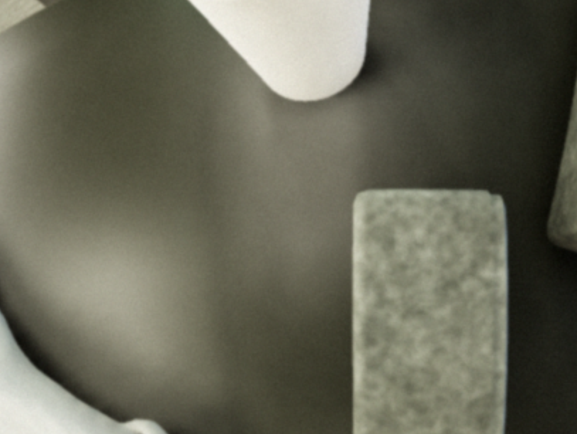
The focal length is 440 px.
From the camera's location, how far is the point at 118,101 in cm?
16.9

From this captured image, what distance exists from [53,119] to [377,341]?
0.563 feet

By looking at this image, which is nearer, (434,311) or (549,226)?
(434,311)

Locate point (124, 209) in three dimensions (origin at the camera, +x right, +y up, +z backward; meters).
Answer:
(-0.062, 0.004, -0.159)

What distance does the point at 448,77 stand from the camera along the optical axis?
5.48 inches

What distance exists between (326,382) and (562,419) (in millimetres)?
79

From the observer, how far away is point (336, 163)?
14.3 centimetres

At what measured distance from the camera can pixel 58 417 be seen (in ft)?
0.382

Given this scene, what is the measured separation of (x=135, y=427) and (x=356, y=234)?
99 mm

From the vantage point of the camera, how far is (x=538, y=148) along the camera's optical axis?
12.8cm

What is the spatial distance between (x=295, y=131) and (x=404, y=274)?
81 millimetres

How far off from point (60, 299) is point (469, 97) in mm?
171

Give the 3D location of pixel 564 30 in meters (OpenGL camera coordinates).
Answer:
(0.099, 0.074, -0.132)

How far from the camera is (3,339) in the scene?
0.137 metres

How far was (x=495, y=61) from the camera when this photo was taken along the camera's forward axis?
0.136 m

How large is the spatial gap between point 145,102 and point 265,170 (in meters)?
0.060

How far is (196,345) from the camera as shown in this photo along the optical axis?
0.144m

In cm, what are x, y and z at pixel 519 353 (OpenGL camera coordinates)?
(7.1, -4.3, -11.9)

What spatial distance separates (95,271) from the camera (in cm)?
15.8
